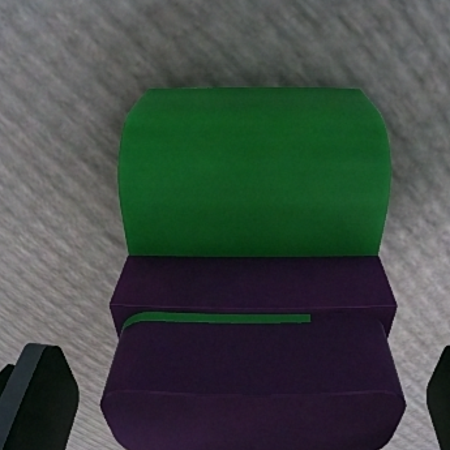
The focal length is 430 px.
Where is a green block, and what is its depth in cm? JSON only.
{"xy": [320, 185], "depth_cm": 9.5}
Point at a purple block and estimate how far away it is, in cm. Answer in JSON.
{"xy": [350, 367], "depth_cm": 7.5}
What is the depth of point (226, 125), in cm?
9.8
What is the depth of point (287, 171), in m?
0.095
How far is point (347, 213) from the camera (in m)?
0.097
